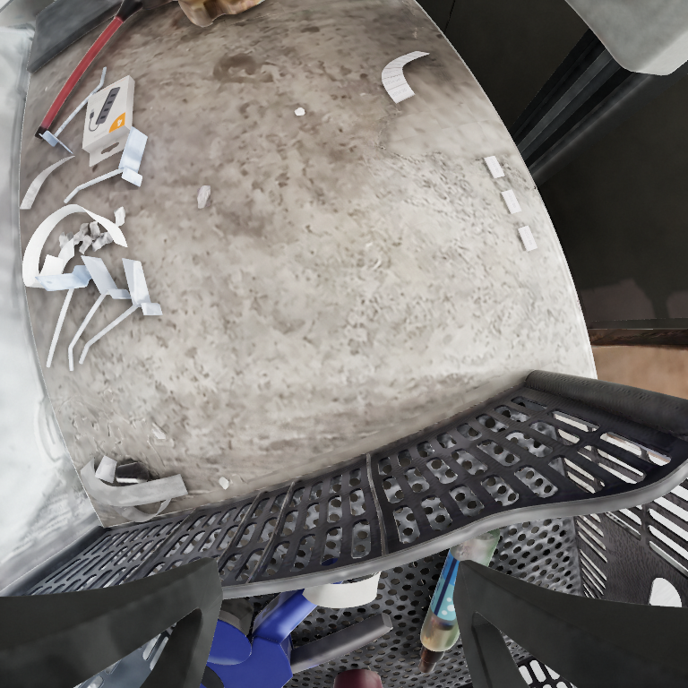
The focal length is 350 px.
Alignment to the white label scraps at [87, 241], two components please: lateral and vertical. Answer in millimeters. Digits only. Positive means left and up.
=> (+249, +158)
How far does the white box at [116, 104] sit to either side of the jaws, in millimeters? Digits only. Use signs: + is left.
=> +240
How far from the tips of my gripper is the black plastic crate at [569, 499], in millimeters? Digits only.
=> 101
How far is it, along the gripper's heading, from the fingertips to the white label strip at [393, 76], in millimeters? Digits only.
=> 185
Relative to the hand, does the white label strip at [393, 76] fall on the left or right?
=> right
L/R offset to the label backing scrap at [127, 492] from the tips, in millimeters? Digits only. Positive means left.
=> +194
How far in front of the tool tip does the white box at [116, 104] sit along the gripper's pointing direction, ignoring sideways offset, in millimeters? Digits only.
=> 182
